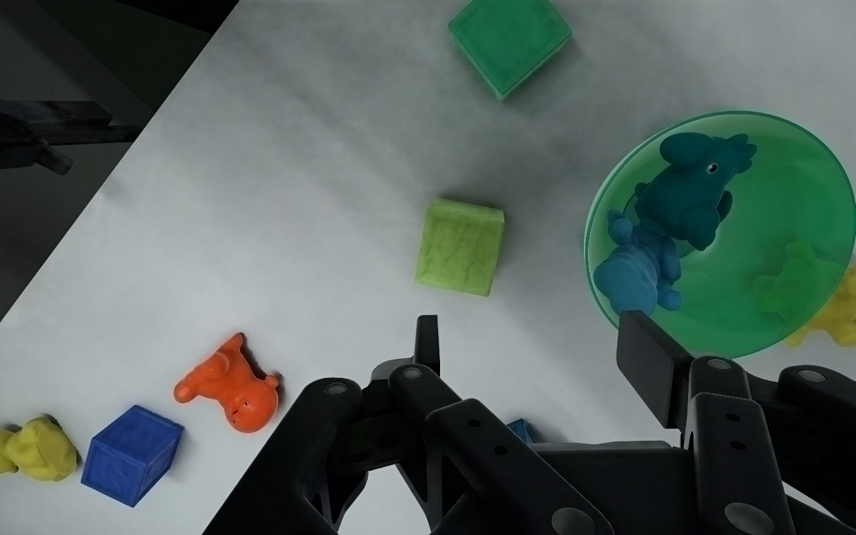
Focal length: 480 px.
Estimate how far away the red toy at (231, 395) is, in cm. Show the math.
Actual size ≈ 8.1 cm
Edges: (202, 361), (261, 429)
Size in pixels = √((261 − 202)² + (429 − 361)²) = 90 px
Distance from the camera = focal length × actual size / size in pixels = 480 × 8.1 / 90 = 43.2 cm
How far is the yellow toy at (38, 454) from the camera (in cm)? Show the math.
Actual size ≈ 6.3 cm
Edges: (38, 417), (38, 480)
Size in pixels = 480 − 417 = 63 px
Distance from the camera = focal length × actual size / size in pixels = 480 × 6.3 / 63 = 48.0 cm
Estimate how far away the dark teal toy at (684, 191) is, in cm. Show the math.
Actual size ≈ 6.7 cm
Edges: (664, 235), (712, 136)
Size in pixels = √((712 − 664)² + (235 − 136)²) = 110 px
Distance from the camera = focal length × actual size / size in pixels = 480 × 6.7 / 110 = 29.2 cm
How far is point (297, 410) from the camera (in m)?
0.105
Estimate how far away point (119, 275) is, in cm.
42.6
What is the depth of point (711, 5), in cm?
31.9
